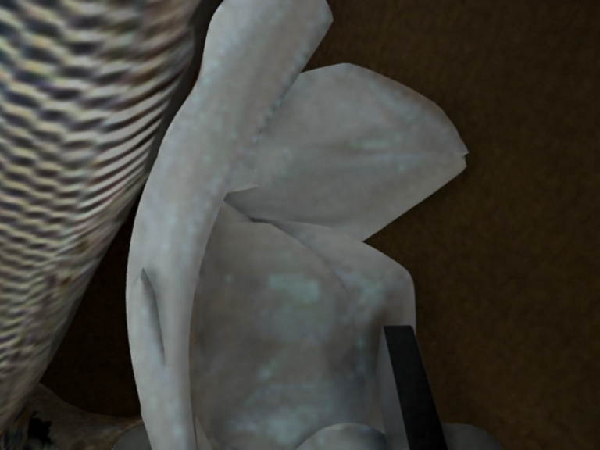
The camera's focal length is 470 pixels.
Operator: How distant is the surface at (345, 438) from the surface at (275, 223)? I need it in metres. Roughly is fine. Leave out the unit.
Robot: 0.05
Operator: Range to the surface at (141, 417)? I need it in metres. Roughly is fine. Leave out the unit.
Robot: 0.33
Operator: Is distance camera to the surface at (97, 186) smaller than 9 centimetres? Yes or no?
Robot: No.
